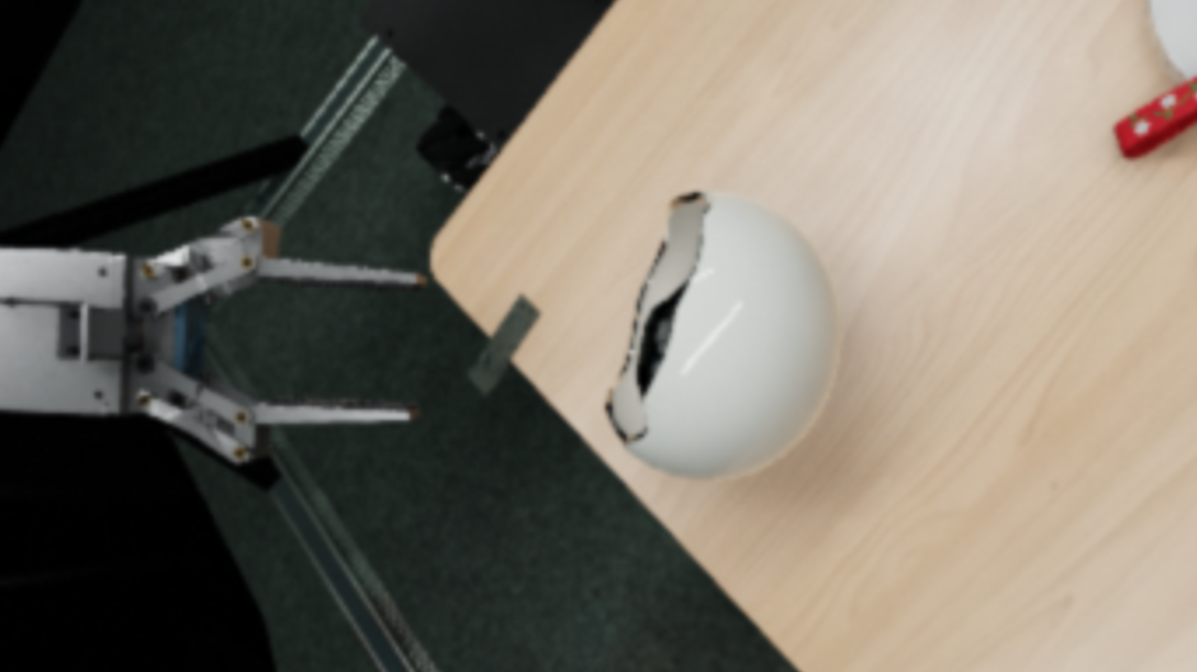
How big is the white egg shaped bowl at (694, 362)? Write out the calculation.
True size ≈ 12.8 cm
Edge pixels: (691, 479), (776, 212)
Size in pixels = sqrt((776 - 691)^2 + (479 - 212)^2) = 280 px
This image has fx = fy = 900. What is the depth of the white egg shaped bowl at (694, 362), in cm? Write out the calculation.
Depth = focal length * true size / size in pixels = 900 * 12.8 / 280 = 41.1 cm
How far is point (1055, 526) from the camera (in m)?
0.428
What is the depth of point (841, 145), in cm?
50.2
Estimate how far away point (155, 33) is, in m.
1.853
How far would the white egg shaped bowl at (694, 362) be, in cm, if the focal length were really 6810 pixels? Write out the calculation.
Depth = focal length * true size / size in pixels = 6810 * 12.8 / 280 = 311.3 cm
